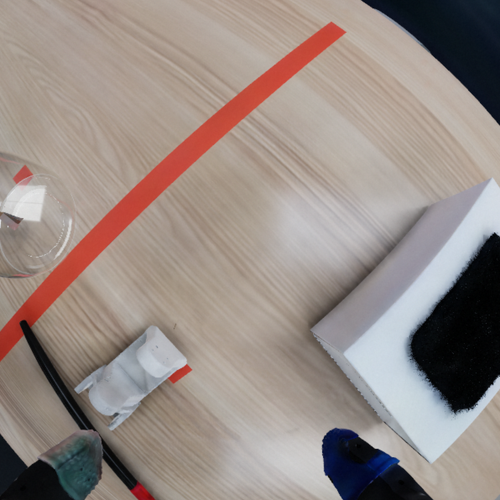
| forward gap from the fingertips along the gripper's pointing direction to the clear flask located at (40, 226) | 111 millimeters. |
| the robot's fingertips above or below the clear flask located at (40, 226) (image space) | Below. |
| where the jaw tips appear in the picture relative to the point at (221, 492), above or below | Above. |
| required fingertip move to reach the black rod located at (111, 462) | 83 millimeters left; 144 millimeters down; 58 millimeters forward. |
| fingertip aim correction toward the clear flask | 113 millimeters left; 45 millimeters up. |
